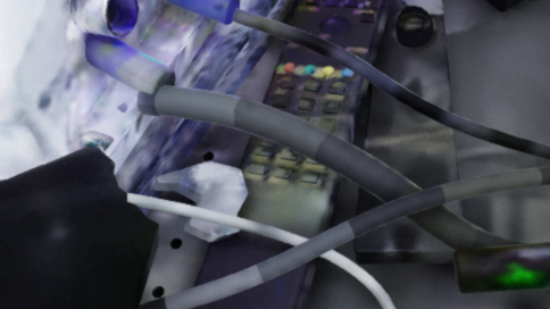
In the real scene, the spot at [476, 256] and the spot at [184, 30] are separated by 0.170 metres, point to point.
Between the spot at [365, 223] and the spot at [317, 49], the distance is 0.086 metres.
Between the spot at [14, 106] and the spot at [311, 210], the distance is 0.133 metres.
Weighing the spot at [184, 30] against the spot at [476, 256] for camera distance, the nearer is the spot at [476, 256].
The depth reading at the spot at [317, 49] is 0.286 metres.
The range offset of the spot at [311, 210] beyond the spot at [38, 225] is 0.069 metres.
